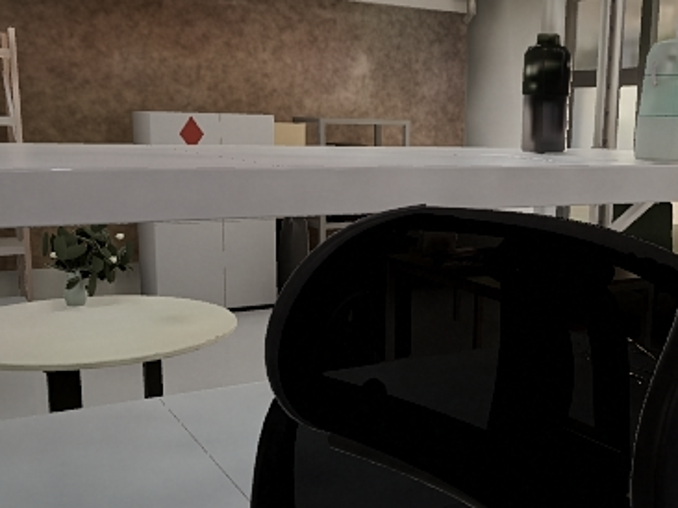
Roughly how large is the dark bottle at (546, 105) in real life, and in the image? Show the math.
Physical span: about 20.4 cm
Edges: (545, 151), (548, 33)
Apparent span = sqrt((548 - 545)^2 + (151 - 33)^2) = 118 px
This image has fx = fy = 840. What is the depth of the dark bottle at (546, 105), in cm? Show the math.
Distance from the camera = focal length * physical span / apparent span = 840 * 20.4 / 118 = 145.2 cm
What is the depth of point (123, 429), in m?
1.287
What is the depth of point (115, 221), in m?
0.776
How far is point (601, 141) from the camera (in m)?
1.862
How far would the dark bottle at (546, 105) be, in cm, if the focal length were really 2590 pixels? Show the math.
Distance from the camera = focal length * physical span / apparent span = 2590 * 20.4 / 118 = 447.8 cm
